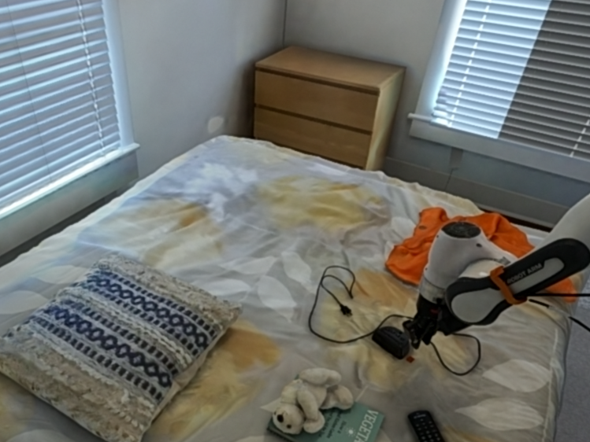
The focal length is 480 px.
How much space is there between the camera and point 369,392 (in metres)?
1.151

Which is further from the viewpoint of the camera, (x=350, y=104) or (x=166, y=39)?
(x=350, y=104)

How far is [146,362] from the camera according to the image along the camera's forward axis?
3.482ft

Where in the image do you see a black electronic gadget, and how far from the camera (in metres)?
(390, 342), 1.280 metres

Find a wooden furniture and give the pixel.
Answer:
(352, 112)

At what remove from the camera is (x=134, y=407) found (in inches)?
38.44

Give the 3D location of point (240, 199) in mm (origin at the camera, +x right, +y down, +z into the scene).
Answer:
(-221, -82, 1883)

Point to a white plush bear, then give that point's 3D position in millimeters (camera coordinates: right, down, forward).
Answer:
[303,402], at (16, 385, 993)

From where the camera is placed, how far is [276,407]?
3.319 feet

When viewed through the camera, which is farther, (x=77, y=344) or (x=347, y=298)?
(x=347, y=298)

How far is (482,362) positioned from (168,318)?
32.19 inches

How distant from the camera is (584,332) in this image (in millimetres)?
2361

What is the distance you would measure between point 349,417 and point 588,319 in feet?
6.079

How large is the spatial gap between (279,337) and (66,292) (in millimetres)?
589

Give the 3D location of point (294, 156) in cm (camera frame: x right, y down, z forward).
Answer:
(-1.5, -28.4, 222.0)

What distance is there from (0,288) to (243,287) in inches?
28.66

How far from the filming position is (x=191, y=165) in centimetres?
207.7

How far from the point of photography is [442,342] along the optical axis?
1.340 meters

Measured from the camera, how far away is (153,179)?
1976mm

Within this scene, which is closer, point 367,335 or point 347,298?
point 367,335
